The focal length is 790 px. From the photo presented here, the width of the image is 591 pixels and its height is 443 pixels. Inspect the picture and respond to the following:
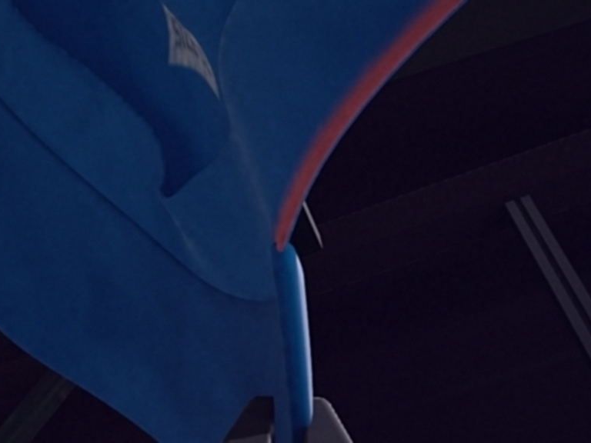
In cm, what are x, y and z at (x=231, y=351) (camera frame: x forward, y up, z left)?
(15.8, -2.6, 1.3)

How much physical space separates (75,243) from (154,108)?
0.140 feet

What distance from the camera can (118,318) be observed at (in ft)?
0.66

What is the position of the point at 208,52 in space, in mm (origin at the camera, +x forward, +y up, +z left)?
(147, 32, 16)

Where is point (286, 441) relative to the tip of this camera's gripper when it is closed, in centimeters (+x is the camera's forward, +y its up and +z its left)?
(1.4, -0.6, 0.1)

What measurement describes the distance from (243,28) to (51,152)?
0.11 m

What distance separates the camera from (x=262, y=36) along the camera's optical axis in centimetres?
8.4

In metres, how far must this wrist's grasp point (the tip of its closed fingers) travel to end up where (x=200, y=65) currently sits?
0.08

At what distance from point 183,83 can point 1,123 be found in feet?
0.17

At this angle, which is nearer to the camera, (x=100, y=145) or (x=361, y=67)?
(x=361, y=67)

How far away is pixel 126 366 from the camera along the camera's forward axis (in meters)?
0.21

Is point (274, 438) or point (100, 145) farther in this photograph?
point (100, 145)

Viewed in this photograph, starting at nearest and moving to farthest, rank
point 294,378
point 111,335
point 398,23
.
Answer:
point 398,23, point 294,378, point 111,335

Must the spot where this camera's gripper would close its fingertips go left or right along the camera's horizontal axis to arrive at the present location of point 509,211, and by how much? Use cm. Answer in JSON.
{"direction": "right", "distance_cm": 34.2}

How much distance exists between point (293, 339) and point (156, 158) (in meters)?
0.09

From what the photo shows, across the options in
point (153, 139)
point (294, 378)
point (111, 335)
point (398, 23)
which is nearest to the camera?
point (398, 23)

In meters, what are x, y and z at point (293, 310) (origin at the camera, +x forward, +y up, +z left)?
(0.089, -0.010, 0.000)

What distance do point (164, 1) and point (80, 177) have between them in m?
0.06

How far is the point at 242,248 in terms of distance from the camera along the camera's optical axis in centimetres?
13.3

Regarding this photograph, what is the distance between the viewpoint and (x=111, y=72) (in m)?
0.19

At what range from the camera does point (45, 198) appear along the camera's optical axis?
0.20 m

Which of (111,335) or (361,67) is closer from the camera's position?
(361,67)

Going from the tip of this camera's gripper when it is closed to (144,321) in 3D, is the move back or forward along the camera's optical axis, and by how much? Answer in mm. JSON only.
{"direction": "forward", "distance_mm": 78}

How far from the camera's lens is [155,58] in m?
0.18

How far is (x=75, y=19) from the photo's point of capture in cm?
19.3

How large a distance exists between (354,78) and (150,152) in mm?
111

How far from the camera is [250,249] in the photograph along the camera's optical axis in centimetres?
12.9
